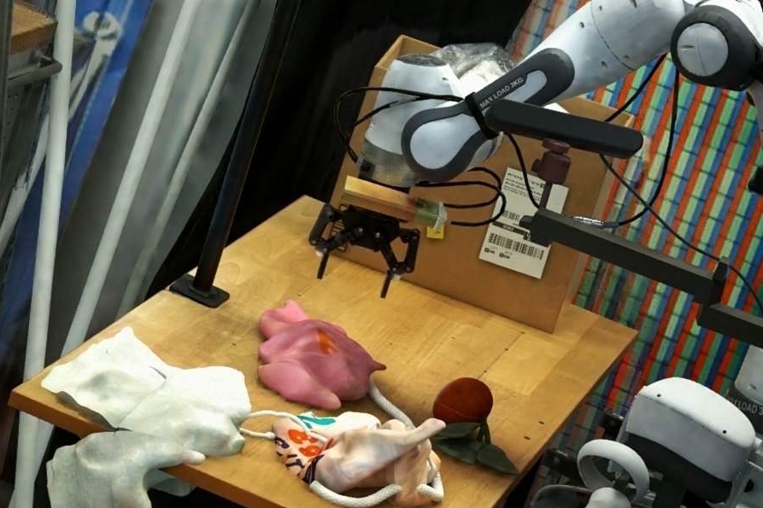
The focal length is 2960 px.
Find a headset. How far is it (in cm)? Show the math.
Position in the image: (717, 439)
Endpoints: (632, 401), (749, 478)
Span in the image = sqrt((749 - 632)^2 + (478 - 401)^2) = 140 px
True span: about 17.8 cm
Distance = focal length * true span / span in the image = 2960 * 17.8 / 140 = 376.3 cm
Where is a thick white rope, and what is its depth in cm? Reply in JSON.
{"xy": [388, 491], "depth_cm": 378.3}
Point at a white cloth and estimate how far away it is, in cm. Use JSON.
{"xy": [206, 420], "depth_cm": 376.5}
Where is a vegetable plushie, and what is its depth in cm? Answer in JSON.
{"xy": [461, 399], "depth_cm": 407.9}
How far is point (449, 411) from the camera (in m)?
4.085
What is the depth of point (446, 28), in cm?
491.4
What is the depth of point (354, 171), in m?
4.605
